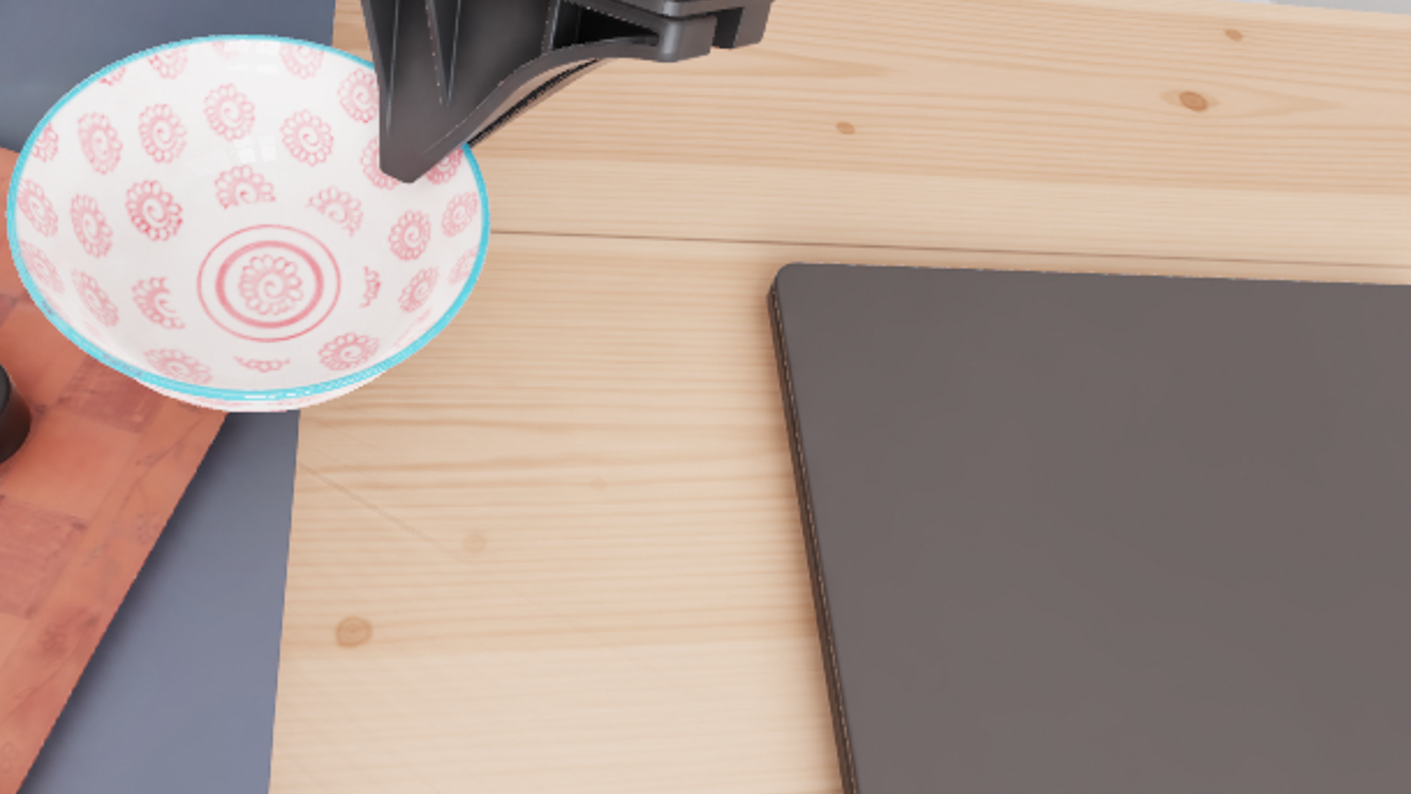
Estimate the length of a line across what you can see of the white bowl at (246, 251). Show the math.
True size ≈ 11.7 cm
Opposite edges: (81, 81), (404, 359)
Size in the image = √((404 − 81)² + (359 − 81)²) = 426 px
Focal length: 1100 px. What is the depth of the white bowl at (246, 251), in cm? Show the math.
Distance from the camera = focal length × true size / size in the image = 1100 × 11.7 / 426 = 30.2 cm
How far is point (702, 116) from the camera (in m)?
0.461
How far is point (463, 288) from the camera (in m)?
0.293
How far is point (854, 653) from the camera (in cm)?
33.3
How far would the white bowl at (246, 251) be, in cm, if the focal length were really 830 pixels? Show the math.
Distance from the camera = focal length × true size / size in the image = 830 × 11.7 / 426 = 22.8 cm
